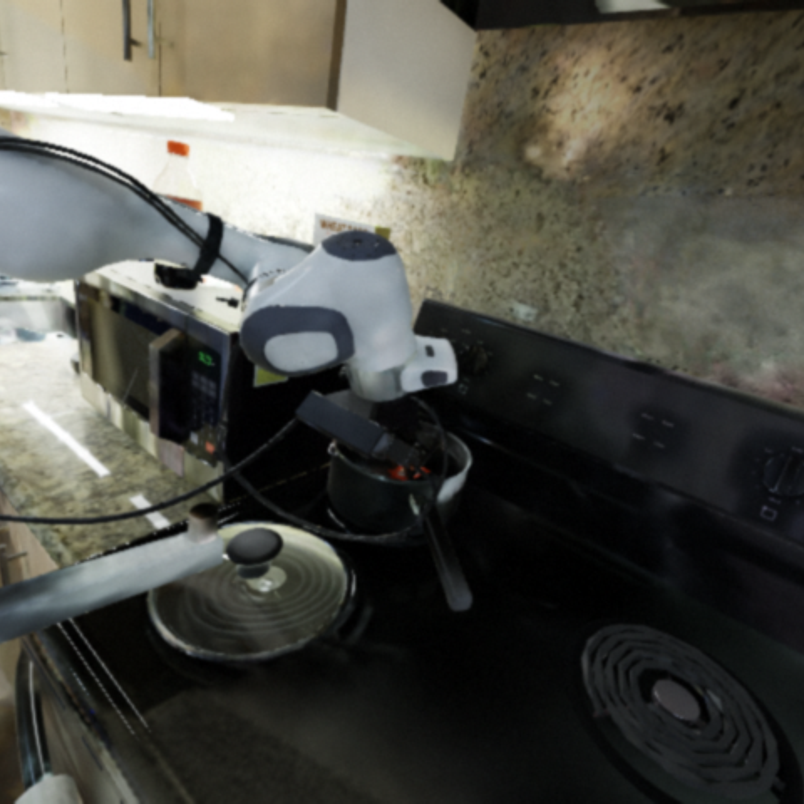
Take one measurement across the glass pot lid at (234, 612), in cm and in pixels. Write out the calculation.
Actual size ≈ 19.6 cm
Edges: (187, 654), (321, 536)
Size in the image = √((321 - 187)² + (654 - 536)²) = 179 px
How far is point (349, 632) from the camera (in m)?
0.491
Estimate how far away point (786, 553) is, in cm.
57.5
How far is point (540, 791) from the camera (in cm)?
38.2
